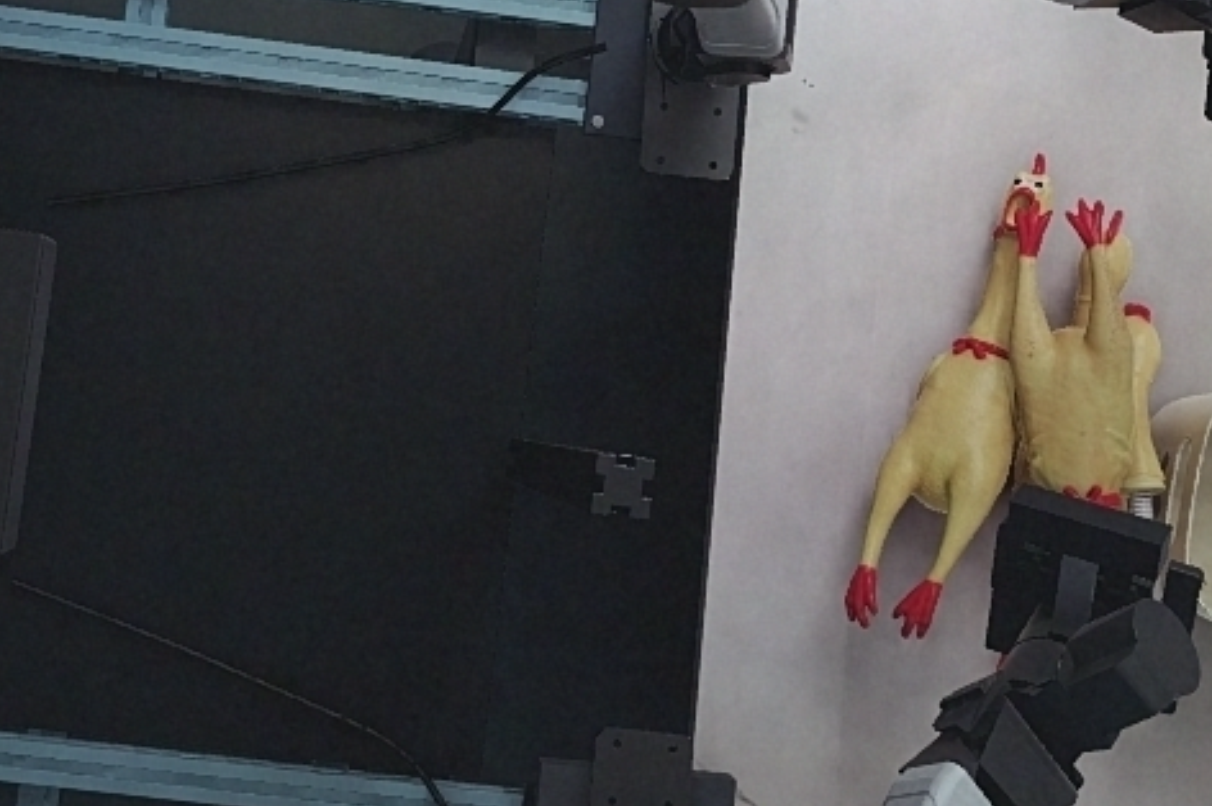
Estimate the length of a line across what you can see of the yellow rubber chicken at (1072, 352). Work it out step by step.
Real size ≈ 8.5 cm
Endpoints: (1009, 355), (1134, 351)
Size in the image = sqrt((1134 - 1009)^2 + (355 - 351)^2) = 125 px
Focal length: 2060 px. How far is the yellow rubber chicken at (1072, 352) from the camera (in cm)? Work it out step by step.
Depth = focal length * real size / size in the image = 2060 * 8.5 / 125 = 140.1 cm
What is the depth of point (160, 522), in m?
1.520
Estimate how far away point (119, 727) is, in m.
1.506
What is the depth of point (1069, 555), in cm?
122.5
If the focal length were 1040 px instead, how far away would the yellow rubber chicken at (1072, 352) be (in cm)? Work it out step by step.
Depth = focal length * real size / size in the image = 1040 * 8.5 / 125 = 70.7 cm
